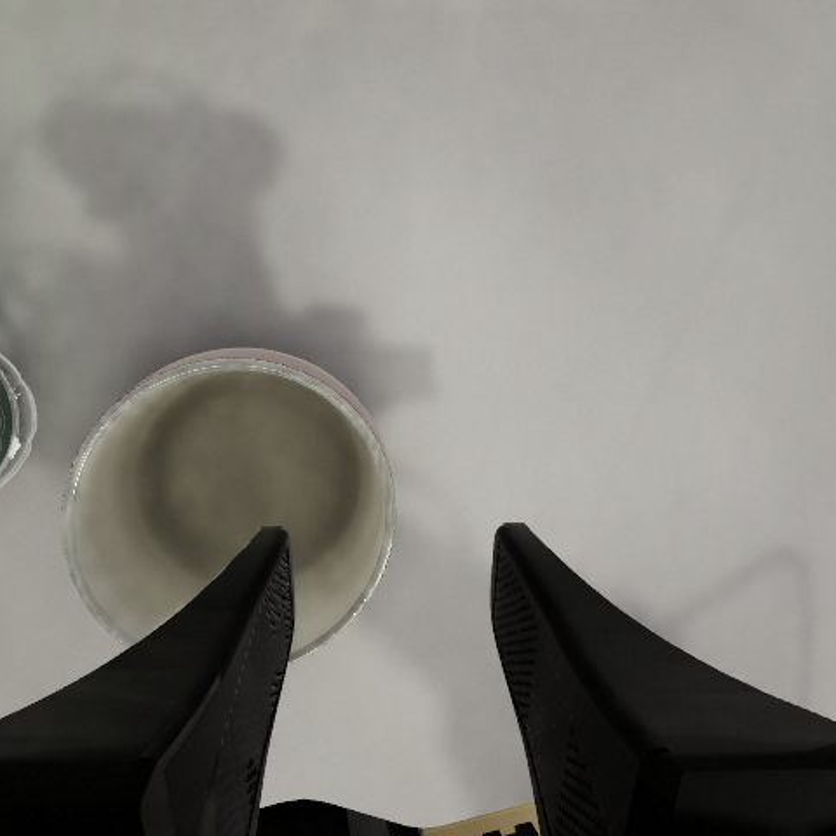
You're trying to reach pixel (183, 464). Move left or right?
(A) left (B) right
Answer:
A
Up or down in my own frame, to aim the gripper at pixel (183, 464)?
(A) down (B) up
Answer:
A
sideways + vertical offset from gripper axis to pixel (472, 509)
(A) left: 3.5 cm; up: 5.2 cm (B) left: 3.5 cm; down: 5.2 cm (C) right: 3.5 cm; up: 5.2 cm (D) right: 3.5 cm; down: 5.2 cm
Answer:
D
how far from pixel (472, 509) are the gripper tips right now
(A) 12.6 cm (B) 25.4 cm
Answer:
A
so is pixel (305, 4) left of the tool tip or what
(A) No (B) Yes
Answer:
B
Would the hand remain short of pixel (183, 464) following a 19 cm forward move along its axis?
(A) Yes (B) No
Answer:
B
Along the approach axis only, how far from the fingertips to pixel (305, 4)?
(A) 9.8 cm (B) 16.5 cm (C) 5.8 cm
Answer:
B
